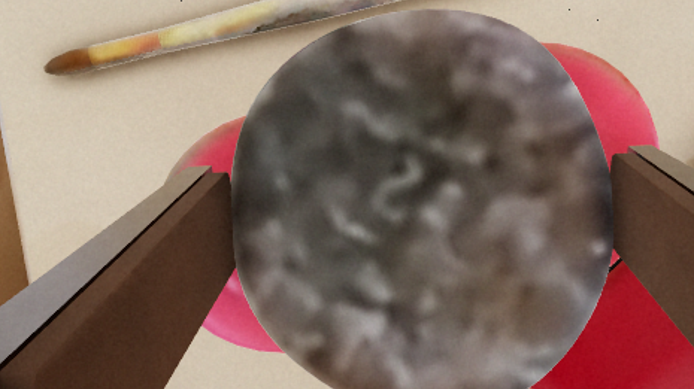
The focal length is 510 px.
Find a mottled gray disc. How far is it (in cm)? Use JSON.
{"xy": [420, 188], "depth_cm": 8.0}
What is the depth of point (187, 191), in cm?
7.1
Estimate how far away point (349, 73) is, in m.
0.08
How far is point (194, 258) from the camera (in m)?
0.07
